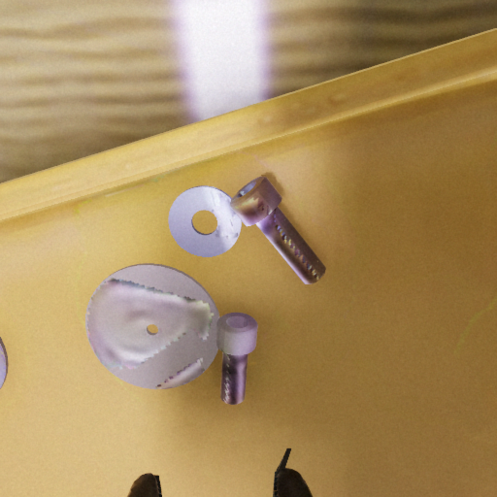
Q1. sideways + vertical offset from gripper axis to the washer at (131, 305)
In cm, please. Count right and up as positive.
A1. -2.2, 0.4

Q2. Which one is the hand closer to, the point at (136, 183) or the bolt at (242, 342)?
A2. bolt at (242, 342)

Q3. Which way must you shift to be aligned with the point at (434, 255): left or right?
A3. right

Q4. In the gripper frame, what is the left/right and up/down move toward the smallest silver washer at (207, 247)? In cm, please. Count right and up as positive.
A4. -0.4, 2.0

